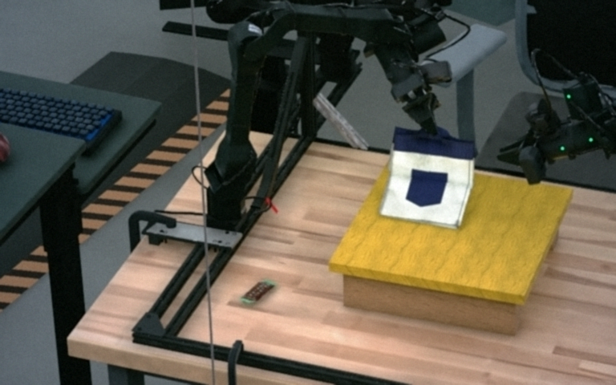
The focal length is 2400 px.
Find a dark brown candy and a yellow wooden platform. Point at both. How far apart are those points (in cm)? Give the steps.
Dark brown candy: at (268, 286), depth ≈ 439.4 cm
Yellow wooden platform: at (451, 280), depth ≈ 423.3 cm
Gap in the image plane ≈ 32.7 cm
Depth gap = 439.4 − 423.3 = 16.1 cm
Total distance = √(gap in the image plane² + depth gap²) = √(32.7² + 16.1²) = 36.4 cm
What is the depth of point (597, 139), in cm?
425.1
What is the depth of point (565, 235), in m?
4.536
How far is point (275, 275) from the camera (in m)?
4.447
